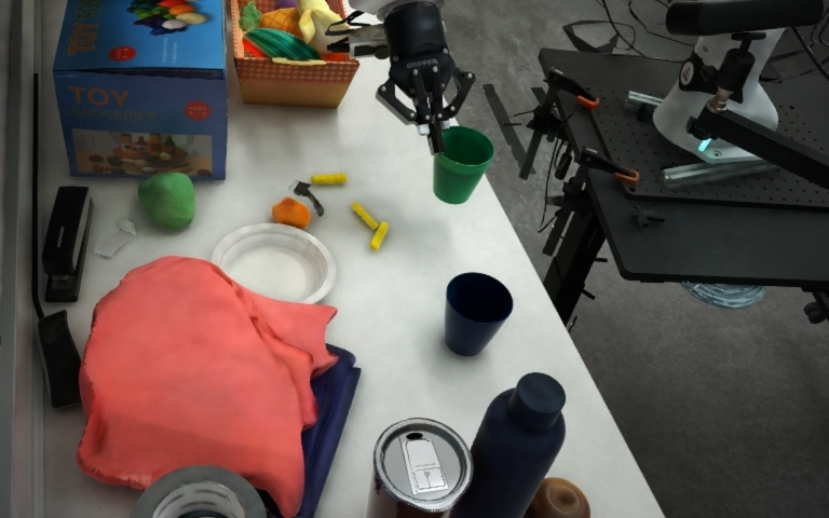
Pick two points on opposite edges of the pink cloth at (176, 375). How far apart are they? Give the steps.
Actual size: about 23.9 cm
Edge pixels: (83, 354), (318, 409)
Apparent size = sqrt((318 - 83)^2 + (409 - 354)^2) = 241 px
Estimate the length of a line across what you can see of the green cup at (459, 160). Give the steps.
Actual size: about 10.3 cm
Edge pixels: (440, 199), (475, 129)
Apparent size = sqrt((475 - 440)^2 + (199 - 129)^2) = 78 px
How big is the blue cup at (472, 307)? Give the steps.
Actual size: about 10.0 cm
Edge pixels: (446, 345), (494, 278)
Apparent size = sqrt((494 - 446)^2 + (345 - 278)^2) = 82 px
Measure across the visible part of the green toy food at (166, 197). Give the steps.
Actual size: about 7.2 cm
Edge pixels: (166, 171), (166, 228)
Apparent size = 228 - 171 = 57 px
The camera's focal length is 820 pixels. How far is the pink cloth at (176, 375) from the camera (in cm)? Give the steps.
Depth = focal length * actual size / apparent size = 820 * 23.9 / 241 = 81.3 cm
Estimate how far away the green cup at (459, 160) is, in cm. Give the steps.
Depth = focal length * actual size / apparent size = 820 * 10.3 / 78 = 108.3 cm
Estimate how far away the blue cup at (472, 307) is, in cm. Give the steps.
Depth = focal length * actual size / apparent size = 820 * 10.0 / 82 = 100.0 cm
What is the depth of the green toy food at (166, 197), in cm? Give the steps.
Depth = focal length * actual size / apparent size = 820 * 7.2 / 57 = 103.6 cm
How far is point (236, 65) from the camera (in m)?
1.180
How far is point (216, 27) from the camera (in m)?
1.070
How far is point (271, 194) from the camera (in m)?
1.132
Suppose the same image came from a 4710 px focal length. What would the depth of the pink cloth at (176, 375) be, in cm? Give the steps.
Depth = focal length * actual size / apparent size = 4710 * 23.9 / 241 = 467.1 cm
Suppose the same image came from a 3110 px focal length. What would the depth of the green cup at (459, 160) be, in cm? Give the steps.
Depth = focal length * actual size / apparent size = 3110 * 10.3 / 78 = 410.7 cm
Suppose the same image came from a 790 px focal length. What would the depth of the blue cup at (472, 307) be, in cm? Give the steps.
Depth = focal length * actual size / apparent size = 790 * 10.0 / 82 = 96.3 cm
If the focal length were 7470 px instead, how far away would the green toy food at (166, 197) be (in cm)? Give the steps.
Depth = focal length * actual size / apparent size = 7470 * 7.2 / 57 = 943.6 cm
